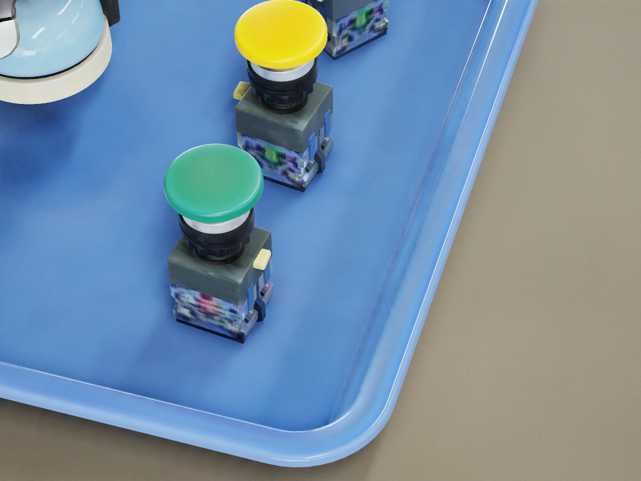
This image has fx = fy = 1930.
### Next, the distance between the green button at pixel (217, 245) and the spot at (332, 53).
About 0.173 meters.

### Out of the green button at pixel (217, 245) and the spot at (332, 53), which is closer in?
The green button at pixel (217, 245).

### Give me the depth of the yellow button at pixel (297, 133).
About 0.798 meters.

### Hey, which is nearer the camera, the spot at (141, 61) or the spot at (357, 416)?
The spot at (357, 416).

### From where this photo was taken, how far away is the spot at (594, 81)?
About 0.872 meters.

### How far into the scene is the spot at (345, 300), counting from the camera?
About 0.785 meters.

### How far into the scene is the spot at (328, 212), counting from the camera?
About 0.818 meters.

### What depth does the camera see the spot at (492, 306) at?
About 0.785 meters.

